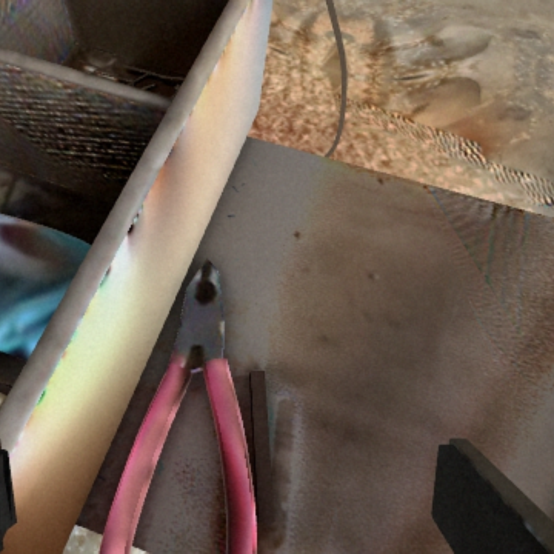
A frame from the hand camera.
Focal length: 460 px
Align with the pink handled pliers at pixel (206, 333): left or right?
Left

By how much, and which way, is point (357, 525) off to the side of the gripper? A rough figure will do.
Right 7 cm

remaining gripper advance to point (357, 525)? A rough figure will do.
Approximately 13 cm

